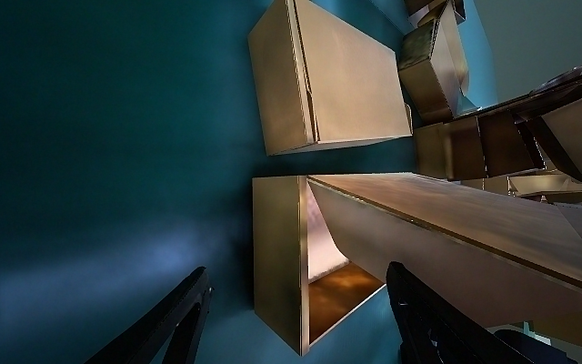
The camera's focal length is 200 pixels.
Depth to the brown cardboard box at (342, 81), please. (Unit: inches) A rough figure will do. Reply in plain English.
It's about 7 in away.

Order pixel (71, 325) and pixel (346, 10) by distance to the camera: which is closest? Reply in plain English.
Closer: pixel (71, 325)

what depth is pixel (509, 127) at
(Unit: inches) A rough figure will do. Reply in plain English.
Roughly 13 in.

